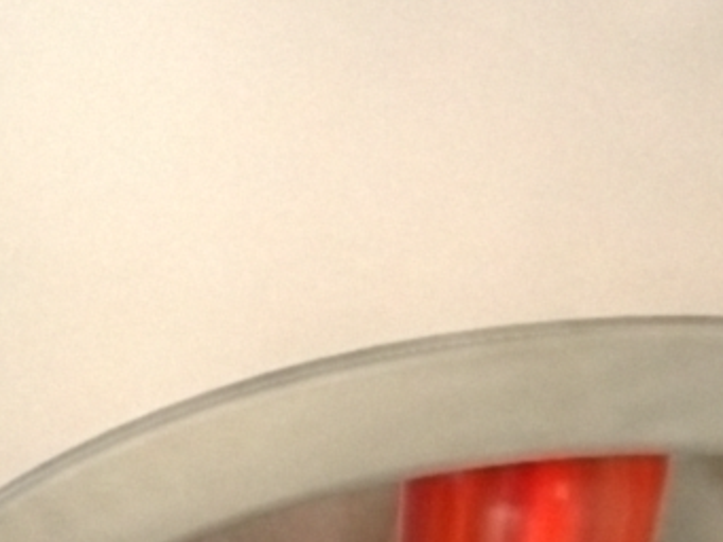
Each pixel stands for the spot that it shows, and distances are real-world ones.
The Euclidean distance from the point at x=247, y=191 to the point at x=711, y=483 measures 10.4 cm.
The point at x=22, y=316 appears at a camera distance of 8.5 cm.
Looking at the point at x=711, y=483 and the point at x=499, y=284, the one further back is the point at x=711, y=483.
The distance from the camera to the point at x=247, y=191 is 7.9 cm.
